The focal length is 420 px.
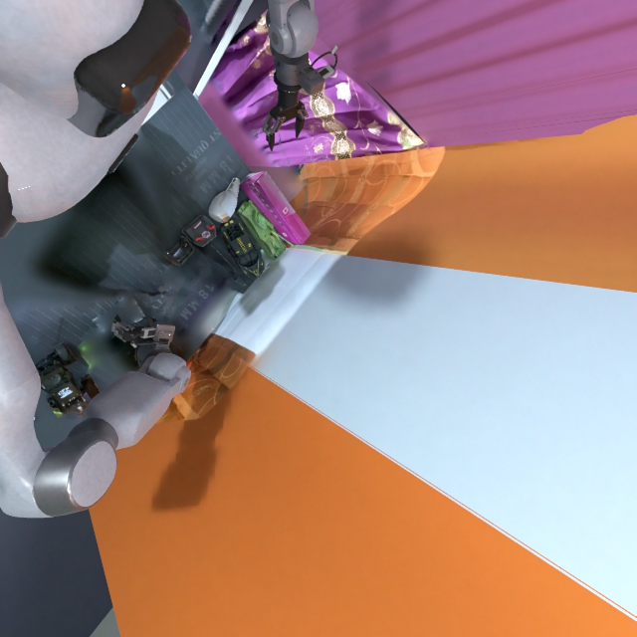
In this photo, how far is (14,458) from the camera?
517mm

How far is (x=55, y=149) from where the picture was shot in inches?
17.64

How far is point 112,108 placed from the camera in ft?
0.912

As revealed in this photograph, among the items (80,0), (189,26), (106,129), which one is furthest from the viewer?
(106,129)

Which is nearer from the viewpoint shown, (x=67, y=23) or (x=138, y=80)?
(x=67, y=23)

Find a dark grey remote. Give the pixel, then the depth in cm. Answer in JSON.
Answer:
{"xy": [206, 230], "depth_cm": 126.6}

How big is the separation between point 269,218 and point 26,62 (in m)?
1.149

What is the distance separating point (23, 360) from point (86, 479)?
179 mm

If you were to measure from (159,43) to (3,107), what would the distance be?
235 mm

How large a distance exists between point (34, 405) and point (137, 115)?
38.4 cm

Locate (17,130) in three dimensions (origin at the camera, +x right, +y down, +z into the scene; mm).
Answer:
(-301, -188, 416)

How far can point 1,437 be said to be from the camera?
0.501m

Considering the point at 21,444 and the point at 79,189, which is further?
the point at 21,444

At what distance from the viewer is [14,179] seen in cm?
43.5

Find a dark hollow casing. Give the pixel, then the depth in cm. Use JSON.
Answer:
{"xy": [186, 251], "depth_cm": 125.6}

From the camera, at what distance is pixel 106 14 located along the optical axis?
0.242 meters

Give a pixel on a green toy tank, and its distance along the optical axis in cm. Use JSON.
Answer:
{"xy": [263, 226], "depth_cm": 131.4}

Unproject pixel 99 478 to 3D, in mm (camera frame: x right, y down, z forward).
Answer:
(-308, 224, 584)

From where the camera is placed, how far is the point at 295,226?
52.68 inches

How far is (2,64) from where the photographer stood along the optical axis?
249 mm
